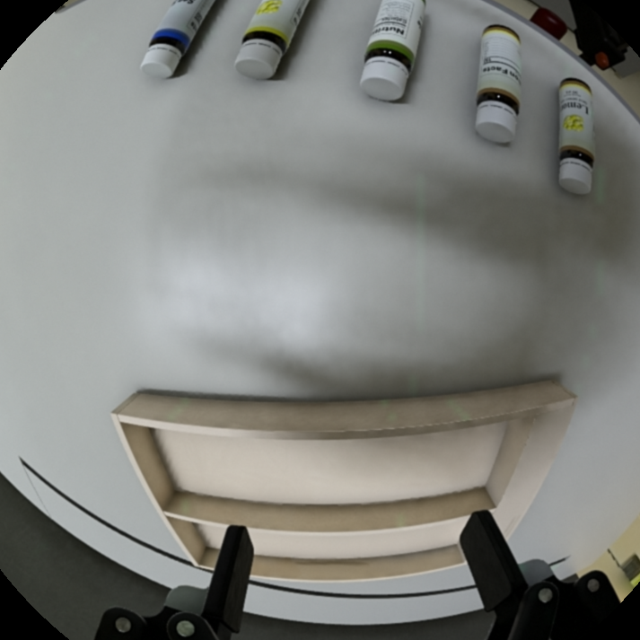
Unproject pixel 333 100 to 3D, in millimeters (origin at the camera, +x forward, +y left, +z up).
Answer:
(109, -6, 107)

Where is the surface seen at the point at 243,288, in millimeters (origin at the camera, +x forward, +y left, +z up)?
(134, 37, 15)

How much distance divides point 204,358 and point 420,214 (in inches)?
5.27

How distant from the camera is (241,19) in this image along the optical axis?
9.3 centimetres

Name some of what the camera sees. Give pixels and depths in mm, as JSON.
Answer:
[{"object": "white bottle", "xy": [271, 13], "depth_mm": 75}, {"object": "light wooden tray", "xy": [324, 506], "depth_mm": 165}]

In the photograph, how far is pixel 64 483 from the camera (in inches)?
7.85

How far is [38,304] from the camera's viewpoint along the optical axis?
0.465 ft

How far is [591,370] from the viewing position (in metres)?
0.14

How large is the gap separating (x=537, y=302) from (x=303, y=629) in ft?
1.91

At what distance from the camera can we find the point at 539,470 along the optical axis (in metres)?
0.13

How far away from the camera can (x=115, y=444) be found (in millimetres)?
168

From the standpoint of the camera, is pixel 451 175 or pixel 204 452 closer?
pixel 451 175

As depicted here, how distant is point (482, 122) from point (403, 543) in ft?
0.97

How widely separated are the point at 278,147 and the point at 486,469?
0.773ft

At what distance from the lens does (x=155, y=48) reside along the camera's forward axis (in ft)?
0.26

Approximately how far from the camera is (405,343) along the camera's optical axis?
0.453 ft

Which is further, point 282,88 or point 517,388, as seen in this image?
point 517,388

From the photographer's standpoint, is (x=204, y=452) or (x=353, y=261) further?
(x=204, y=452)
